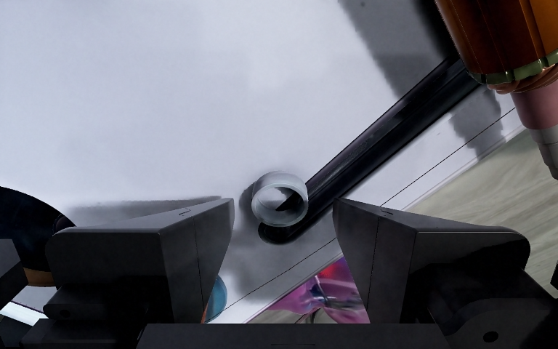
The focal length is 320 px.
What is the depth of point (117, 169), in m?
0.155
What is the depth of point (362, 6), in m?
0.115
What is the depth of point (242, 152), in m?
0.149
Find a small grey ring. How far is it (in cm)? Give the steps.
Position in the image: (263, 216)
Edge pixels: (251, 198), (307, 198)
Size in pixels = 307 - 251 = 56 px
Actual size ≈ 2.6 cm
Depth = focal length × actual size / size in pixels = 320 × 2.6 / 56 = 14.9 cm
